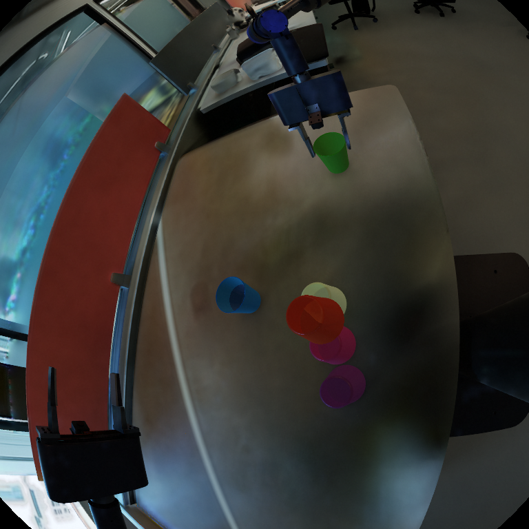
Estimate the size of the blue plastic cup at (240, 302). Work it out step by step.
Physical span ≈ 10.1 cm
Edge pixels: (218, 285), (254, 312)
Span in pixels = √((254 − 218)² + (312 − 285)²) = 45 px
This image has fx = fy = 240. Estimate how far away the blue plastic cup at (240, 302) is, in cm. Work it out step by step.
Depth = focal length × physical span ÷ span in pixels = 240 × 10.1 ÷ 45 = 53.9 cm
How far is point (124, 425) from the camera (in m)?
0.25
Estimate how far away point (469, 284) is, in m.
0.57
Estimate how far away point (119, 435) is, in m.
0.23
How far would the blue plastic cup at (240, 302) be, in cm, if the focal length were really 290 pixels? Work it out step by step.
Depth = focal length × physical span ÷ span in pixels = 290 × 10.1 ÷ 45 = 65.1 cm
